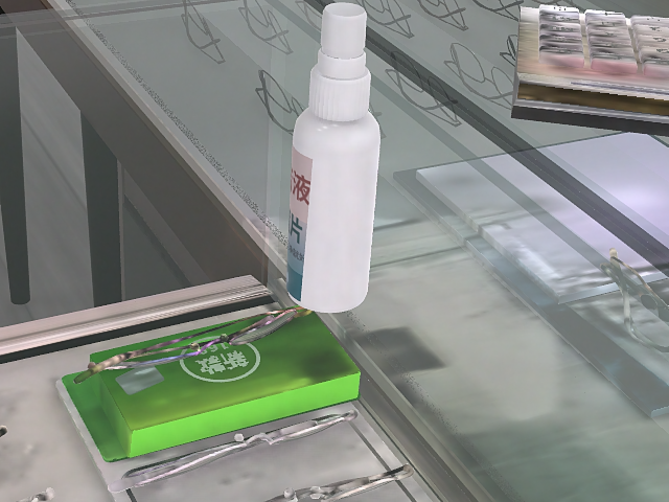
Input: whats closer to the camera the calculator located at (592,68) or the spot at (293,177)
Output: the spot at (293,177)
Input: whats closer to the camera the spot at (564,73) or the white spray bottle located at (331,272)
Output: the white spray bottle located at (331,272)
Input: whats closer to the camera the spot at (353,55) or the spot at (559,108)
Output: the spot at (353,55)
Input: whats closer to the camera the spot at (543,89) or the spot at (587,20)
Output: the spot at (543,89)
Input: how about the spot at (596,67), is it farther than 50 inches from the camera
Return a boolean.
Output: false
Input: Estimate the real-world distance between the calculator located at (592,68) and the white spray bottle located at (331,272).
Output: approx. 9.4 inches
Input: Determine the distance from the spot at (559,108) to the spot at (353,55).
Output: approx. 7.5 inches
